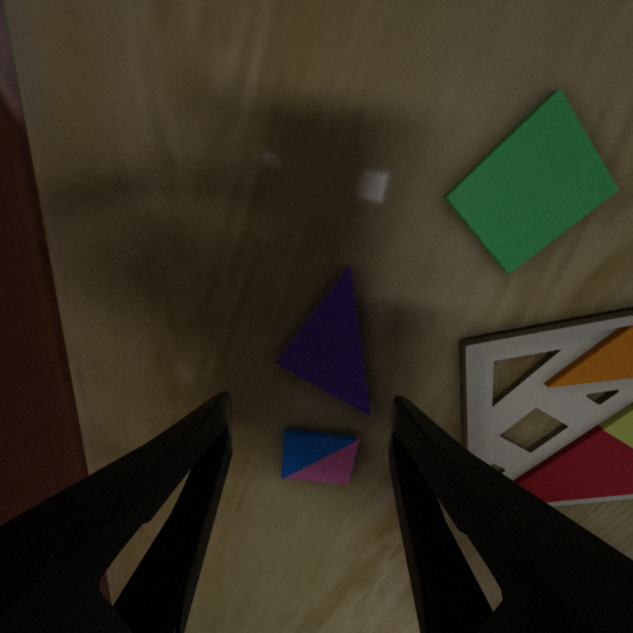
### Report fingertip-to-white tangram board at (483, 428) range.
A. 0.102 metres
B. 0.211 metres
A

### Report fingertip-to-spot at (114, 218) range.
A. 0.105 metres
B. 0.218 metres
A

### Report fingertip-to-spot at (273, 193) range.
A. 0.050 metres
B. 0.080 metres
B

